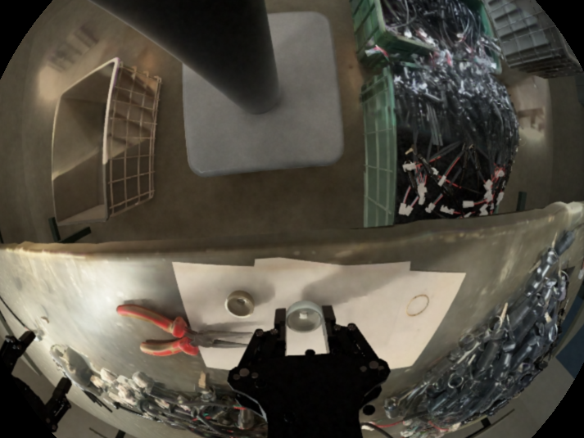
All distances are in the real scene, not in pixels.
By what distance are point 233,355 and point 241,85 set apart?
37.1cm

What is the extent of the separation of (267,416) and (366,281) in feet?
0.428

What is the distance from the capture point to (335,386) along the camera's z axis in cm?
9.2

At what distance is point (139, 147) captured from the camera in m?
0.725

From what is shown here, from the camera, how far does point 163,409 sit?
9.44 inches

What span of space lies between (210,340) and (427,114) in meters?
0.683

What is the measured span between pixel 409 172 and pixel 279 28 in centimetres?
57.6

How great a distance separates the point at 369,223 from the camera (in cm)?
89.5

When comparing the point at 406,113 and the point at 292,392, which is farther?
the point at 406,113

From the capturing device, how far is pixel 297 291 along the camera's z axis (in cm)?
17.7

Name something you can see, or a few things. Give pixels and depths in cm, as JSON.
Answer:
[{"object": "round cap", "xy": [307, 319], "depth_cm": 17.1}, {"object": "plastic bin", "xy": [95, 189], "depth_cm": 85.7}, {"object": "green crate", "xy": [383, 115], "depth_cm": 63.1}]

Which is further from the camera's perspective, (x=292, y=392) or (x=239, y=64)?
(x=239, y=64)

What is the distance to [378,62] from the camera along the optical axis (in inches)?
27.90

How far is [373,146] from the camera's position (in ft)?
2.493

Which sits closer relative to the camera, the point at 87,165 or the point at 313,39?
the point at 313,39

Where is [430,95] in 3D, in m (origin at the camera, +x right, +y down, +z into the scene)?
(0.375, -0.335, 0.460)

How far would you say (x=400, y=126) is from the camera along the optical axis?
54.7 centimetres

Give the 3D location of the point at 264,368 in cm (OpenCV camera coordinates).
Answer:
(-1.5, 8.4, 10.6)
